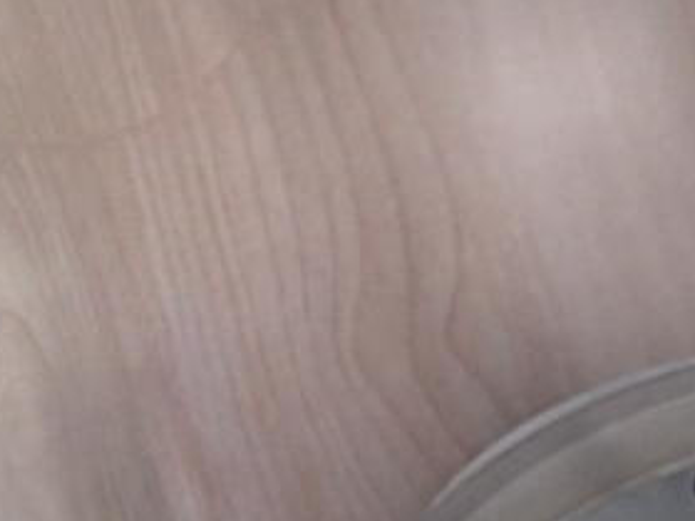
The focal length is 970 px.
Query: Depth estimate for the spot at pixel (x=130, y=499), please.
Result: It's about 0.265 metres away.
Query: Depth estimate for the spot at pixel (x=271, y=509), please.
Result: It's about 0.259 metres away.
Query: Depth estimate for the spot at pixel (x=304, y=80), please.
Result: It's about 0.272 metres away.
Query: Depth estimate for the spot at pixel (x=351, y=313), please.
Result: It's about 0.262 metres away.
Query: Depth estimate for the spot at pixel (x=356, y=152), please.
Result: It's about 0.268 metres away.
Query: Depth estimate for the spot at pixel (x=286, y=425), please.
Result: It's about 0.261 metres away.
